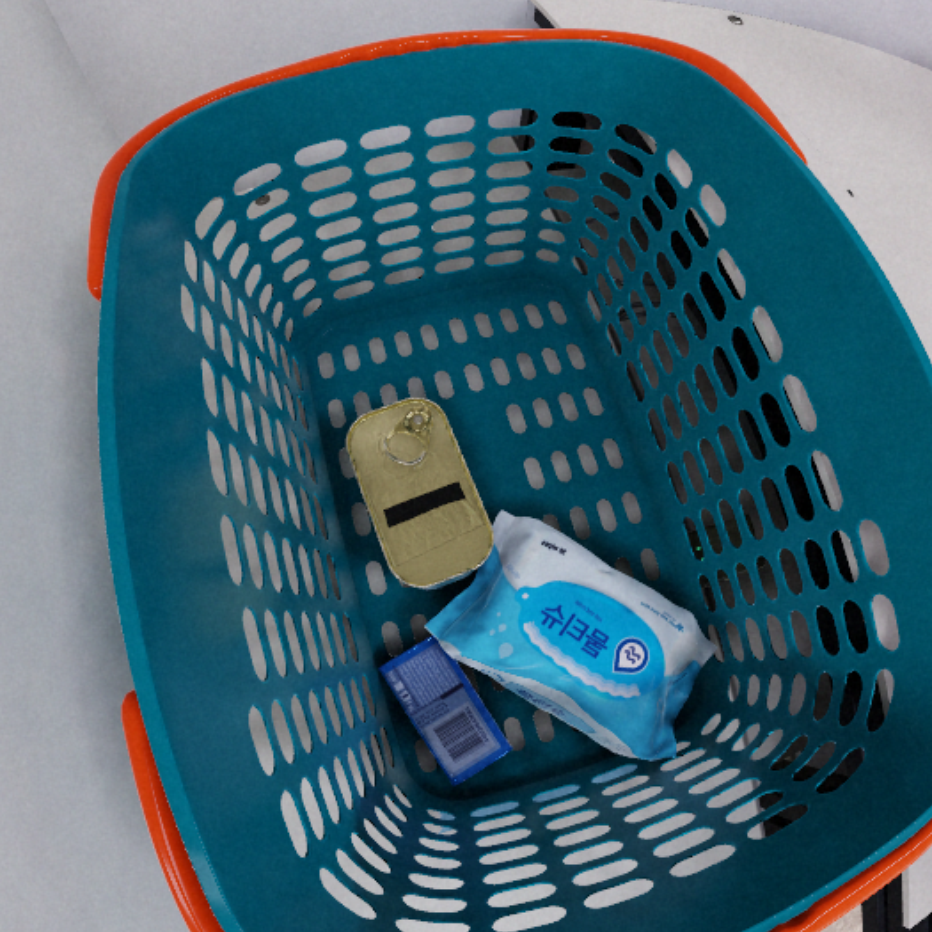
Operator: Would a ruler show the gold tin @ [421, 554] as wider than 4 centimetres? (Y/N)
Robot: Y.
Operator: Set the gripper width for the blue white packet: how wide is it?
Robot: 8.5 centimetres.
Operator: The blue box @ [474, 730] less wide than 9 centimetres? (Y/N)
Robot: Y.
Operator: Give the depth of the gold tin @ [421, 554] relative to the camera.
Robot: 28.7 centimetres.
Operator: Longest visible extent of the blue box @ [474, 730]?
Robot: 7.8 centimetres.
